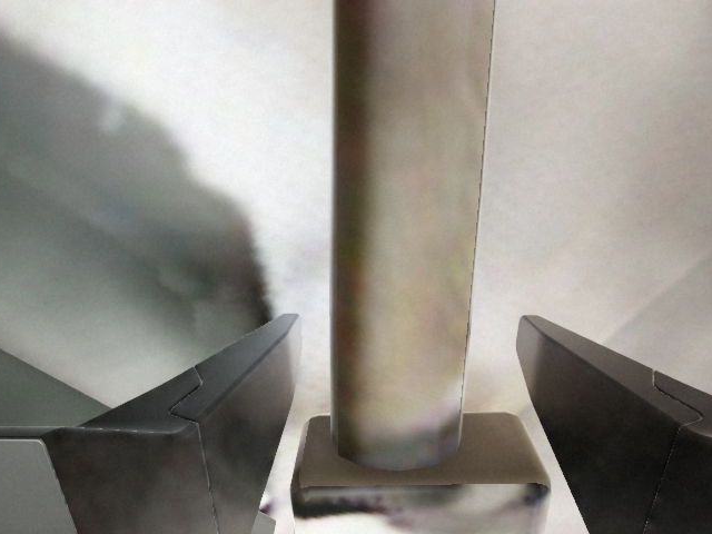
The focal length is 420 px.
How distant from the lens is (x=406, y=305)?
0.085m

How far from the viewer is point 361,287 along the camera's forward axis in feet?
0.281

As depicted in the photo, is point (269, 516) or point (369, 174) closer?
point (369, 174)

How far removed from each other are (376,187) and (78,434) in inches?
2.22

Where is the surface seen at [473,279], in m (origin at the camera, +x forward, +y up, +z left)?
(0.090, -0.003, -0.026)

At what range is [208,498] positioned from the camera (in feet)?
0.206

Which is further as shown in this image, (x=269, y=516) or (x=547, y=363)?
(x=269, y=516)

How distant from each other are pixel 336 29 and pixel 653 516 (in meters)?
0.092

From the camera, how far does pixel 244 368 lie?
75mm

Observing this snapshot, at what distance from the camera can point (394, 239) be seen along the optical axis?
8.0 cm

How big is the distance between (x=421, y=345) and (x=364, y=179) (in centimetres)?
3.6

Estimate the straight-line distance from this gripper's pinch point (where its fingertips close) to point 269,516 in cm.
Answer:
8.9

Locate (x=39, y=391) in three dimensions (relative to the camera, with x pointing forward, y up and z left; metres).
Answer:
(0.121, -0.034, 0.087)

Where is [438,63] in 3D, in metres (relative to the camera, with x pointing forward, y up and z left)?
(0.070, 0.034, -0.014)

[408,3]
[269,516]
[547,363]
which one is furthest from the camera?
[269,516]

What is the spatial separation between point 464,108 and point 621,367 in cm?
5.4

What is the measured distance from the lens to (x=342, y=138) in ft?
0.256

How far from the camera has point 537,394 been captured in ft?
0.308

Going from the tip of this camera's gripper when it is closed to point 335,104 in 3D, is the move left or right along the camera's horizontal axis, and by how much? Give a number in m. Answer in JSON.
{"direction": "left", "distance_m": 0.018}

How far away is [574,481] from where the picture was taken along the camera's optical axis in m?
0.081

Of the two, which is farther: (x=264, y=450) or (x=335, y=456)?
(x=335, y=456)

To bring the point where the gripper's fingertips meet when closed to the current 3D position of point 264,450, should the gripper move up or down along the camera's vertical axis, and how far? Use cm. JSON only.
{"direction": "down", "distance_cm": 1.9}

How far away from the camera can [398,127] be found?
73 mm

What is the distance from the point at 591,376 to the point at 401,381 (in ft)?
0.122

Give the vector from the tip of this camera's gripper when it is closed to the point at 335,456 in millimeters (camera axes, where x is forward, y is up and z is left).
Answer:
(-5, -30, 19)

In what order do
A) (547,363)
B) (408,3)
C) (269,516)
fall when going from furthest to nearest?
(269,516) > (547,363) > (408,3)

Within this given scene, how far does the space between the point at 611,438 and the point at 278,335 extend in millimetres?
65
